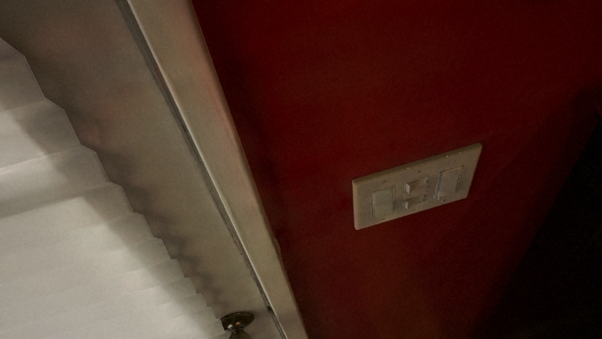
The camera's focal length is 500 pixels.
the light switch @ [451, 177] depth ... 65.9 centimetres
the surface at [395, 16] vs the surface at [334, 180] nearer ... The surface at [395, 16]
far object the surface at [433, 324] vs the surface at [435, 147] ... The surface at [433, 324]
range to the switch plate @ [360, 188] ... 62.5 centimetres
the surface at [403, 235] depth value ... 78.3 centimetres
